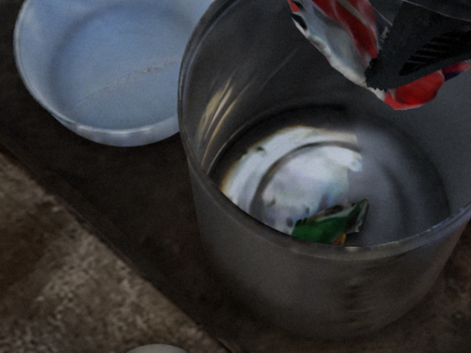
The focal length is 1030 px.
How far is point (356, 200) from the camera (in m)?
0.688
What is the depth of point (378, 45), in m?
0.495
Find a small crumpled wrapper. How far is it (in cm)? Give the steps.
Location: (329, 221)
Endpoints: (326, 209), (337, 237)
Apparent size = √((337 - 326)² + (237 - 209)²) = 30 px
Actual size ≈ 2.0 cm
Depth = focal length · actual size / apparent size = 1030 · 2.0 / 30 = 68.7 cm
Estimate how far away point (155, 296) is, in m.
0.584
